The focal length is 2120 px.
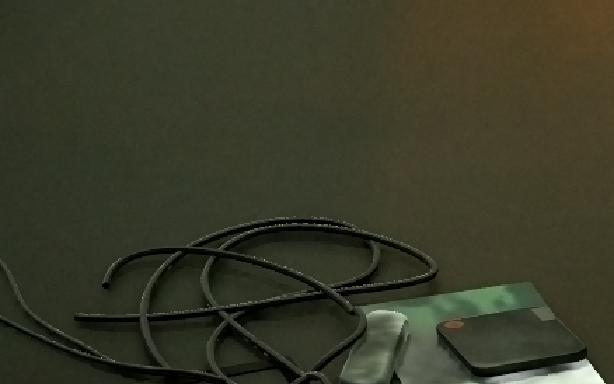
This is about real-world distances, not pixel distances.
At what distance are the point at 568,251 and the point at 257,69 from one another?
0.49m

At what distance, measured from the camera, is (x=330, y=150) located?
6.133ft

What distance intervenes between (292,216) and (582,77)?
0.40m

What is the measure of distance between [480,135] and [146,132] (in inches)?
11.87

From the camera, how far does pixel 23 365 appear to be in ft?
5.02

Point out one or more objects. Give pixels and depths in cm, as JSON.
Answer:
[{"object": "elongated rounded box", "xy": [387, 338], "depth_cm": 151.2}]

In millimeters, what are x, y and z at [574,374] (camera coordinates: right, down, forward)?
(187, 128, 1484)

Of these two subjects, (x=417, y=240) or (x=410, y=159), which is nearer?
(x=417, y=240)

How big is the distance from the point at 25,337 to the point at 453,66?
637 millimetres

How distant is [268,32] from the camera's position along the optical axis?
2.15 meters

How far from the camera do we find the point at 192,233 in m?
1.72

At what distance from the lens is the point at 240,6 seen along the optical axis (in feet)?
7.32

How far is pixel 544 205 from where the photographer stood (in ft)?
5.74

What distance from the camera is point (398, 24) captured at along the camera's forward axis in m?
2.17

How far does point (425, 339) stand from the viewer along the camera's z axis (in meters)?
1.54

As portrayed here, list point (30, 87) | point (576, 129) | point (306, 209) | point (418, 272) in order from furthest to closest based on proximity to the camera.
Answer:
point (30, 87) > point (576, 129) > point (306, 209) > point (418, 272)

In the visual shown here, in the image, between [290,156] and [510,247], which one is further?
[290,156]

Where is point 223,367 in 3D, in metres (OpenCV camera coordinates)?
(-0.059, 0.125, 1.510)
